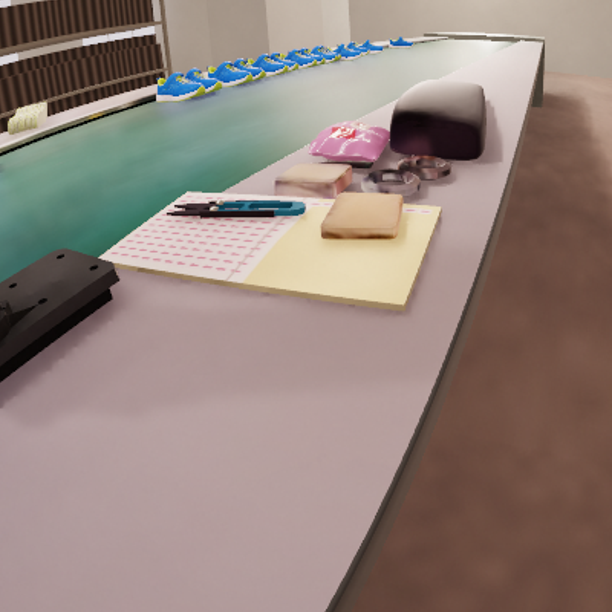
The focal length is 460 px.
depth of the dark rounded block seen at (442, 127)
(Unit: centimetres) 40.1cm
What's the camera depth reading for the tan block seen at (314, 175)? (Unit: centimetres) 36.4cm
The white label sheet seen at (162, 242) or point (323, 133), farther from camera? point (323, 133)
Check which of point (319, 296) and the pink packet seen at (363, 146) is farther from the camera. the pink packet seen at (363, 146)
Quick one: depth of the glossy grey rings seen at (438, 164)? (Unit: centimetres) 39.2cm
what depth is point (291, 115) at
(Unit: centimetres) 78.9cm
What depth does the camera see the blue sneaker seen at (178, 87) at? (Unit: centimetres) 111.6cm
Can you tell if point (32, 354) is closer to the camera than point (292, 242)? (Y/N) Y
